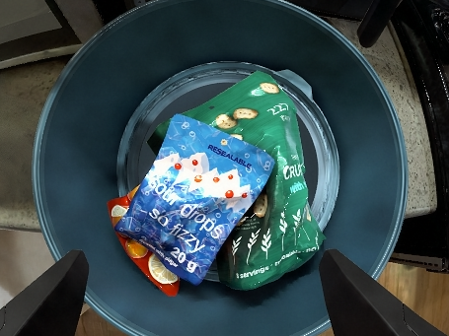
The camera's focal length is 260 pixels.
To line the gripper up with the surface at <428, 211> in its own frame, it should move 35.3 cm to the right and 12.5 cm down.
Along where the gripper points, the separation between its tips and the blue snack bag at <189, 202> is 9.1 cm.
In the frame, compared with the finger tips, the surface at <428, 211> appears higher.
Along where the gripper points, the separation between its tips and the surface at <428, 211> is 16.5 cm.
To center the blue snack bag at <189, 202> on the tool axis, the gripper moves 0.9 cm to the left and 3.8 cm down.
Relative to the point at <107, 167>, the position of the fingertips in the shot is lower.
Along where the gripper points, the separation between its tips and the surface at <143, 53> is 19.8 cm.
